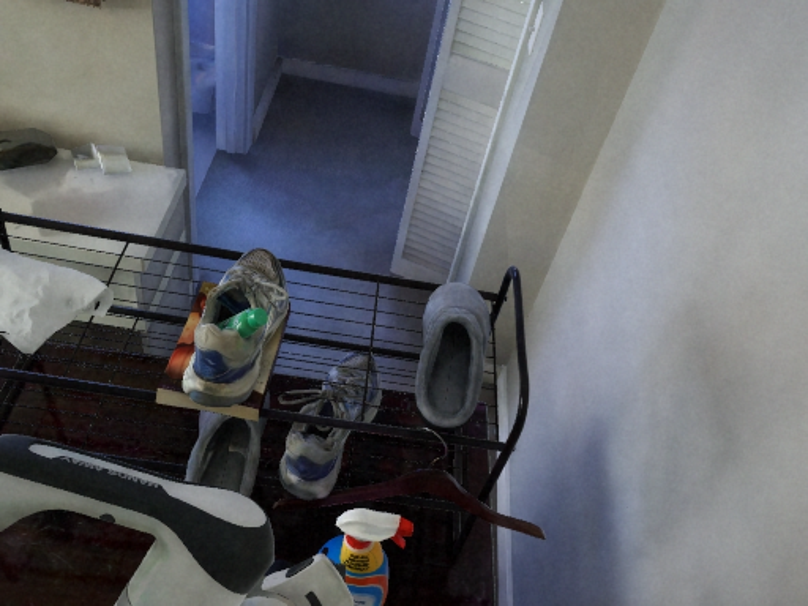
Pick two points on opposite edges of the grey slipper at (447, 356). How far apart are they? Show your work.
Actual size ≈ 9.0 cm
Endpoints: (419, 354), (484, 360)
Size in the image = sqrt((484 - 419)^2 + (360 - 354)^2) = 65 px
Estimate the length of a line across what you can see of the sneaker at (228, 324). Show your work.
Actual size ≈ 9.0 cm
Endpoints: (202, 313), (267, 342)
Size in the image = sqrt((267 - 202)^2 + (342 - 313)^2) = 71 px
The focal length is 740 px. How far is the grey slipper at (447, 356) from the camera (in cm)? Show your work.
Depth = focal length * actual size / size in the image = 740 * 9.0 / 65 = 102.5 cm
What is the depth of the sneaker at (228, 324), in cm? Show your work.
Depth = focal length * actual size / size in the image = 740 * 9.0 / 71 = 93.8 cm
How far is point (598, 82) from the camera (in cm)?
172.0
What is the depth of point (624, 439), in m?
1.392
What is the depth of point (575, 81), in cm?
172.1
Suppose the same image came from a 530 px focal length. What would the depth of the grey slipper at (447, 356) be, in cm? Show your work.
Depth = focal length * actual size / size in the image = 530 * 9.0 / 65 = 73.4 cm
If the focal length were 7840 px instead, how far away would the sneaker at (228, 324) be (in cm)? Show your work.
Depth = focal length * actual size / size in the image = 7840 * 9.0 / 71 = 993.8 cm
